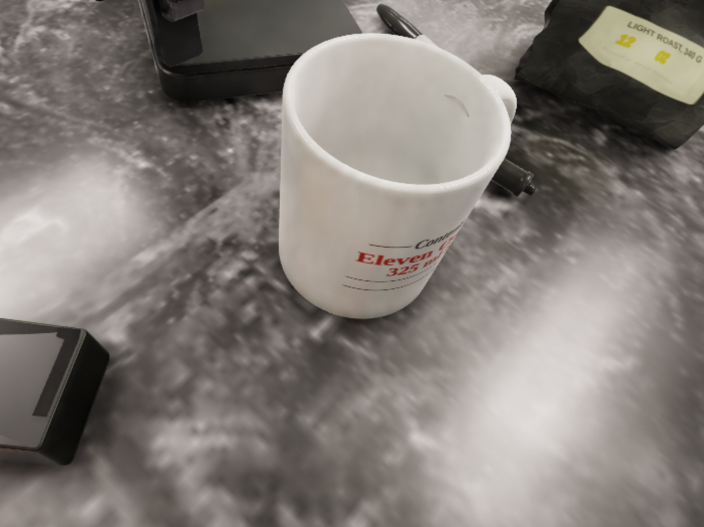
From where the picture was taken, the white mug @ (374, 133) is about 223 millimetres away.
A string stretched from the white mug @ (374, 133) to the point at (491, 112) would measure 63 millimetres.
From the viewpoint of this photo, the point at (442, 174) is 216 millimetres away.
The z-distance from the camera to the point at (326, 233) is 171 millimetres.
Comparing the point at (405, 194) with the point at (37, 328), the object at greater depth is the point at (37, 328).
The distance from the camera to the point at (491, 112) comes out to 175 millimetres.
